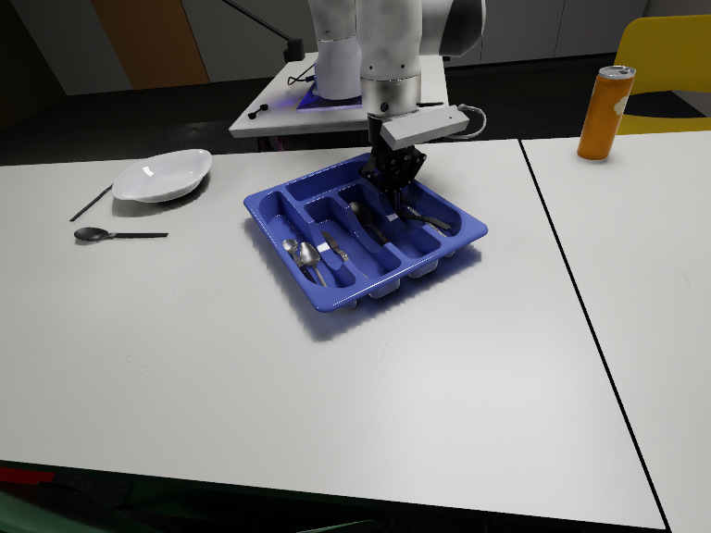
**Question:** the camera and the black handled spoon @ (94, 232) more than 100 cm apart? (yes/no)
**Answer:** No

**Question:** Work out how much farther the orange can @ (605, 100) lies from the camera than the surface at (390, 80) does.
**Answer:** 14.8 cm

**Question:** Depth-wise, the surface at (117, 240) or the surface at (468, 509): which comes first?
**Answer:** The surface at (468, 509)

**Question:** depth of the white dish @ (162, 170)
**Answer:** 92.7 cm

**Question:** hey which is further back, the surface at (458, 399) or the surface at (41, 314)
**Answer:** The surface at (41, 314)

